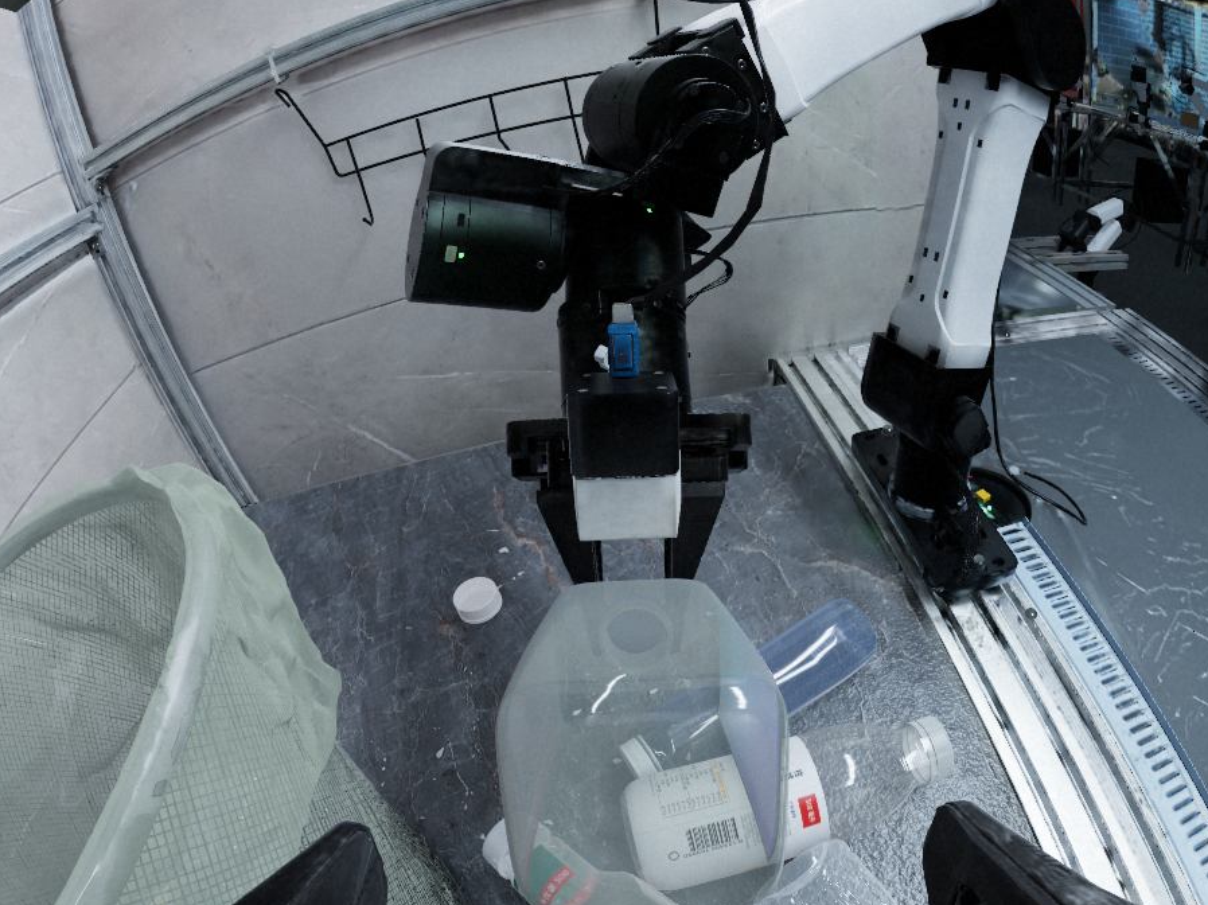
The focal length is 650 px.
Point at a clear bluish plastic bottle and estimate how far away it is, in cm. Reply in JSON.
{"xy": [799, 667], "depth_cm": 38.7}
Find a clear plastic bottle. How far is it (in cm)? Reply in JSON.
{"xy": [639, 823], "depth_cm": 12.0}
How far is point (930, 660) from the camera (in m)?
0.426
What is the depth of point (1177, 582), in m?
0.414
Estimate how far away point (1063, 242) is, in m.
0.994
